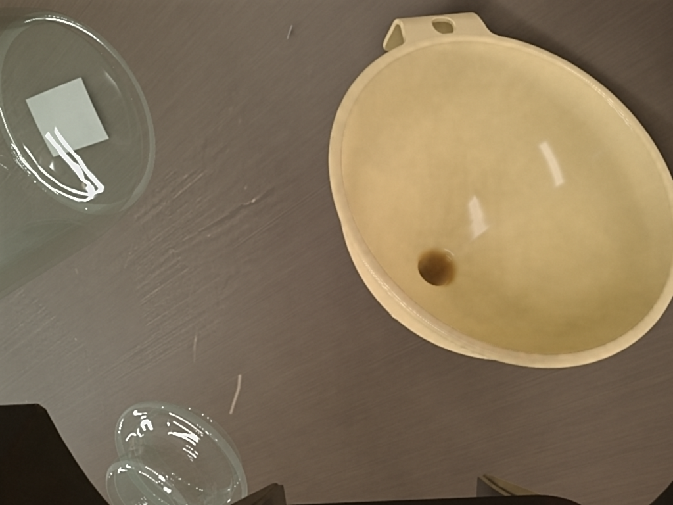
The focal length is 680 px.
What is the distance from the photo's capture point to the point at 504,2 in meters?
0.24

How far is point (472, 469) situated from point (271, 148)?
19.0cm

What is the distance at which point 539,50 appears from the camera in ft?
0.78

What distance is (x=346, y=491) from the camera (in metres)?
0.39

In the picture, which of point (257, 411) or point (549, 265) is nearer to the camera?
point (549, 265)

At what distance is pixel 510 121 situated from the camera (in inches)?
10.17

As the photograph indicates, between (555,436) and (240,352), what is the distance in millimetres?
171

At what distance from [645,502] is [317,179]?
0.697 ft

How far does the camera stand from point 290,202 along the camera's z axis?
319 millimetres

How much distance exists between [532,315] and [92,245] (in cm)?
25.6

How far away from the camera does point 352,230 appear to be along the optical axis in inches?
7.46

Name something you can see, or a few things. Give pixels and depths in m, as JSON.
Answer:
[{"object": "funnel", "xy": [472, 200], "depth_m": 0.273}]

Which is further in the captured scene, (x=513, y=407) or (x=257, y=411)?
(x=257, y=411)

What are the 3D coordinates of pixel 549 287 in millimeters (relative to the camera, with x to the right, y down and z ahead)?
(79, 13, 252)

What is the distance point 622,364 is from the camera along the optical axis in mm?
287

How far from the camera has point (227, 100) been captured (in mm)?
309

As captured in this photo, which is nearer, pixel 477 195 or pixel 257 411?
pixel 477 195

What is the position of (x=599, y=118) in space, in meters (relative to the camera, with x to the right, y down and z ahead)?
(0.094, -0.048, 0.241)
